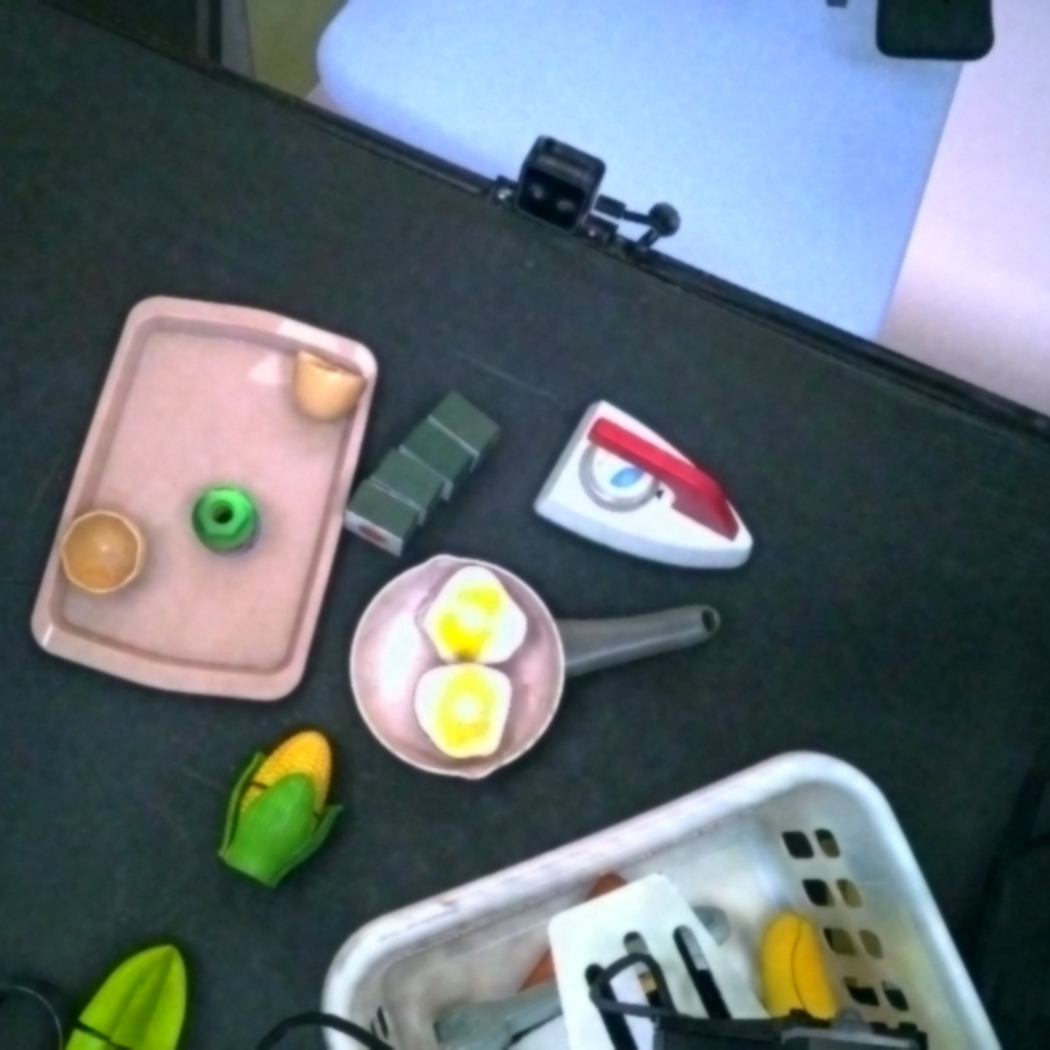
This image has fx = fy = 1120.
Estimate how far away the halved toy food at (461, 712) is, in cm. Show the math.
True size ≈ 5.1 cm
Endpoints: (461, 662), (461, 759)
Size in pixels = 759 - 662 = 97 px
Depth = focal length * true size / size in pixels = 1120 * 5.1 / 97 = 58.9 cm
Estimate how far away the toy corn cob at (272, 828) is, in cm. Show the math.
True size ≈ 5.6 cm
Endpoints: (238, 869), (313, 781)
Size in pixels = sqrt((313 - 238)^2 + (869 - 781)^2) = 116 px
Depth = focal length * true size / size in pixels = 1120 * 5.6 / 116 = 54.1 cm
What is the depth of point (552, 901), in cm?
59.3
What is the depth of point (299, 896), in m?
0.59
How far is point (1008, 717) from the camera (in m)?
0.65
